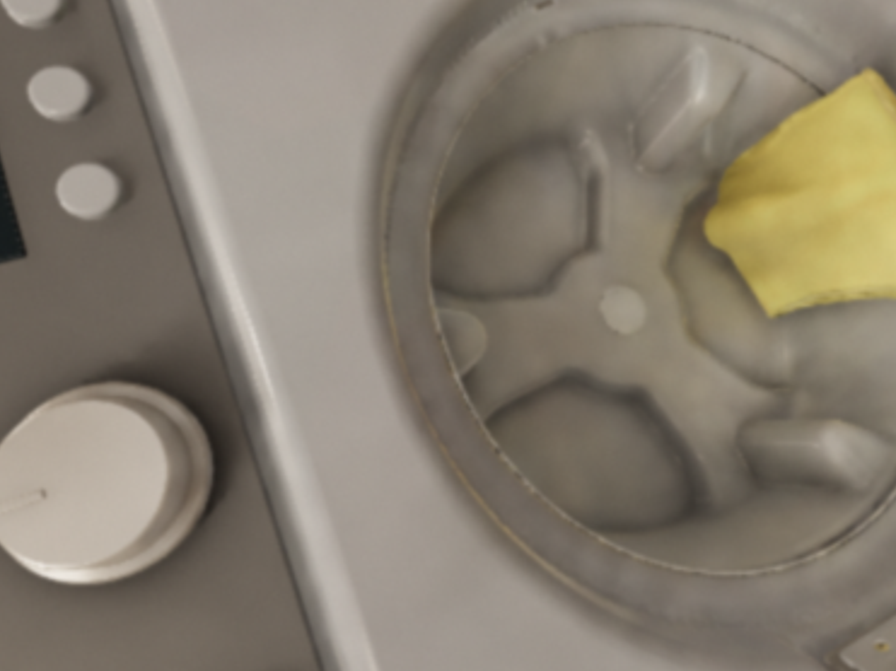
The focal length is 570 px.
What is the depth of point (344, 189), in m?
0.165
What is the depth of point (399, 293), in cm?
19.0
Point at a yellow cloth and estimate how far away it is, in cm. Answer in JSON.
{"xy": [880, 211], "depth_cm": 25.4}
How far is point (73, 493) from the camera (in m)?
0.131
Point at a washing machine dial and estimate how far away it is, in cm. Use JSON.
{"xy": [51, 505], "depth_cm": 13.0}
